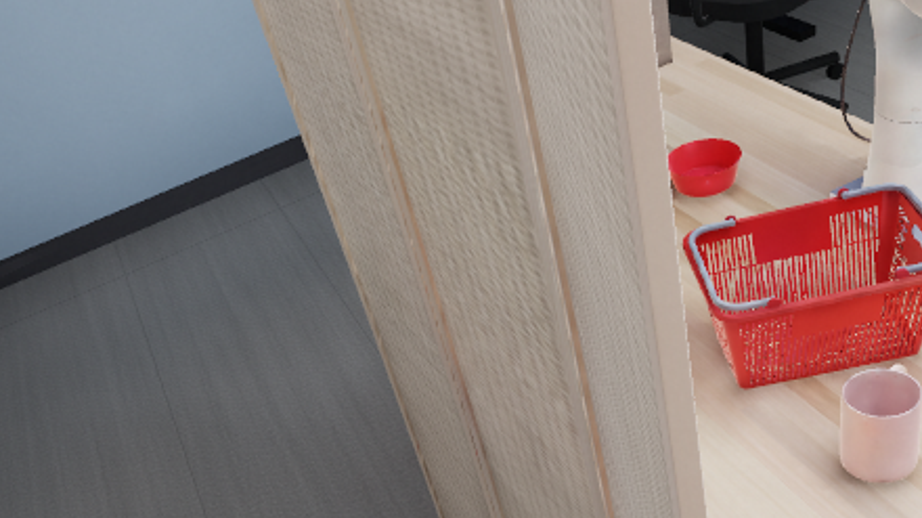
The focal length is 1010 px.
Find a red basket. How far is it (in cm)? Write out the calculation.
Location: (816, 319)
Endpoints: (810, 203), (850, 368)
Size in pixels = √((850 − 810)² + (368 − 203)²) = 170 px
Actual size ≈ 21.7 cm
Distance = focal length × actual size ÷ size in pixels = 1010 × 21.7 ÷ 170 = 128.9 cm
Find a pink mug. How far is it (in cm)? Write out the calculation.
Location: (866, 418)
Endpoints: (881, 369), (881, 481)
Size in pixels = 481 − 369 = 112 px
Actual size ≈ 12.2 cm
Distance = focal length × actual size ÷ size in pixels = 1010 × 12.2 ÷ 112 = 110.0 cm
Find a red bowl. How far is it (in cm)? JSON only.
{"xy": [694, 170], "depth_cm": 168.1}
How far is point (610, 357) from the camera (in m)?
0.73
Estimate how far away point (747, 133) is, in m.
1.73
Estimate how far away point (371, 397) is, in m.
2.73
